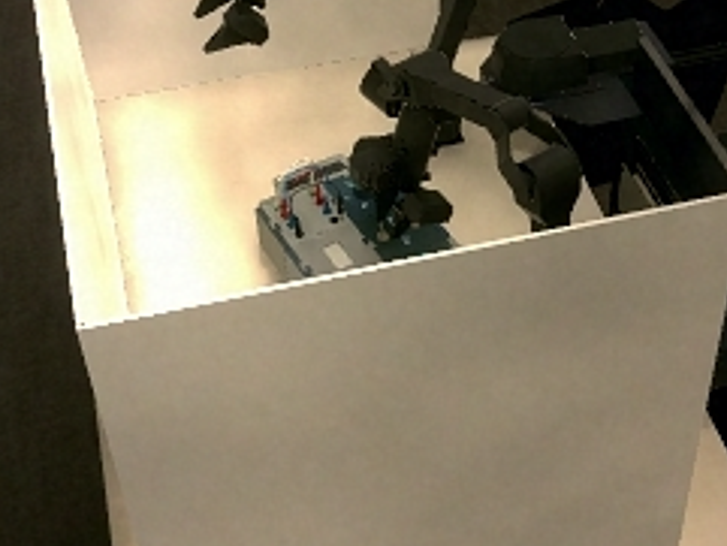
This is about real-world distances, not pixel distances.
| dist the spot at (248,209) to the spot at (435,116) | 0.47m |
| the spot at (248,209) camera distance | 2.11m |
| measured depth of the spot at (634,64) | 2.08m |
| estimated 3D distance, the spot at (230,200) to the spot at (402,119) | 0.45m |
